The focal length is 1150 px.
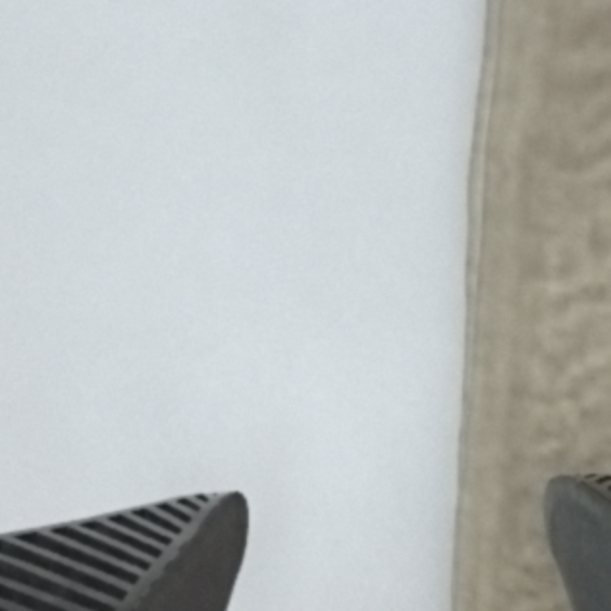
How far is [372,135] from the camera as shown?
0.664 ft

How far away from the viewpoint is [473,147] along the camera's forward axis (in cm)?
18.8

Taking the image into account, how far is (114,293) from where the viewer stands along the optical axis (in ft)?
0.813

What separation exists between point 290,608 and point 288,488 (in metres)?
0.029

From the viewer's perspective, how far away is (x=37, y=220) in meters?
0.255

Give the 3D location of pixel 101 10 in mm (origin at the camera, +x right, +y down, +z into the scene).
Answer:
(-40, -57, 229)

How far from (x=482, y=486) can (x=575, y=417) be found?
2.4cm

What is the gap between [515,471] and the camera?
7.84 inches

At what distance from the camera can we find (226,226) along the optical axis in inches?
8.90

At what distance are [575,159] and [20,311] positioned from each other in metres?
0.141

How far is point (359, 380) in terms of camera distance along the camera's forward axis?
21.8cm

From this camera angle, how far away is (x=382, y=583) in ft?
0.749

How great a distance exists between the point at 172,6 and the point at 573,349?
0.325 feet

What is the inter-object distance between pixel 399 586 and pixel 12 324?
0.109 meters

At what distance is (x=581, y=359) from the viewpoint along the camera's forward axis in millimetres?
186

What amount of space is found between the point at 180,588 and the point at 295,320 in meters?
0.107

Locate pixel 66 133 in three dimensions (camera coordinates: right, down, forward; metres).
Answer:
(-0.049, -0.035, 0.243)

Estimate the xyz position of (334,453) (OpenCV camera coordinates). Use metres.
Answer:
(0.006, 0.029, 0.226)
